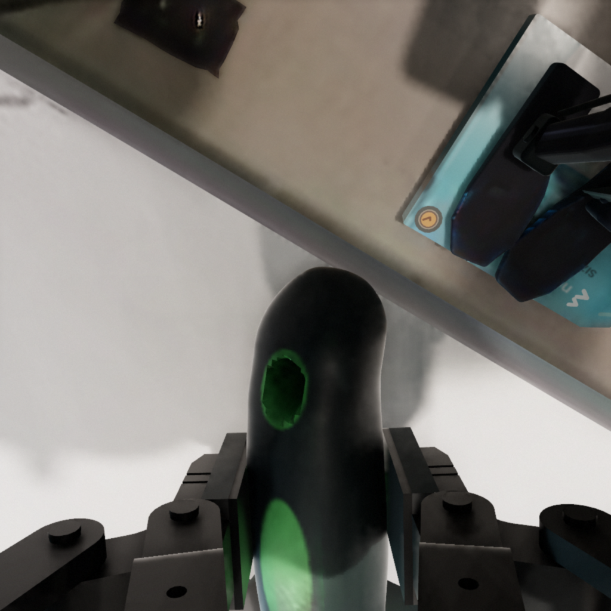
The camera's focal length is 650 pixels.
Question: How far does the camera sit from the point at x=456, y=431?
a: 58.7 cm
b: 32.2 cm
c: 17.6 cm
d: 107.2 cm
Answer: c

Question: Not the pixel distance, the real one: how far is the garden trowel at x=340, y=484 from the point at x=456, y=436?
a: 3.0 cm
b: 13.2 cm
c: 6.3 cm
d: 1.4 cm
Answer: c

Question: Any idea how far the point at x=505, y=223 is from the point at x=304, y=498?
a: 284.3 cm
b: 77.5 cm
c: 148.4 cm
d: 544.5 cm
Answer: b

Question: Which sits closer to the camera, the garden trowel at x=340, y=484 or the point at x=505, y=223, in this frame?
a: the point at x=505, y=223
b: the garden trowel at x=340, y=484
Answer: b

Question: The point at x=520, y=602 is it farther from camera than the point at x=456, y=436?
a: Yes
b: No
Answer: b

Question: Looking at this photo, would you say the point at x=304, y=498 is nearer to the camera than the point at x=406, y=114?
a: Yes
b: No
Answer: a

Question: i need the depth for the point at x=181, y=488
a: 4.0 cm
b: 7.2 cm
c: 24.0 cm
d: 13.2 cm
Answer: d

